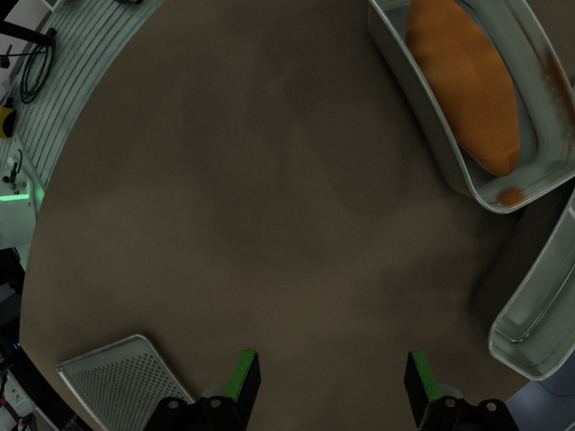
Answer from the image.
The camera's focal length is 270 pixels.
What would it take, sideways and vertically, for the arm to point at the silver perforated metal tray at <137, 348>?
left: 226 millimeters, down: 80 millimeters

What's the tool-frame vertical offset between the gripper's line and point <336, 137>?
up: 129 millimeters

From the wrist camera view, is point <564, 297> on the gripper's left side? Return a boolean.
false

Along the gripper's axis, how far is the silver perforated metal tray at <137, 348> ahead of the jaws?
approximately 79 millimeters

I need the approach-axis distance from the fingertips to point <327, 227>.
approximately 80 millimeters

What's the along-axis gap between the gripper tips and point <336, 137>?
approximately 81 millimeters

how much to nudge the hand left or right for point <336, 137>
right: 3 millimeters

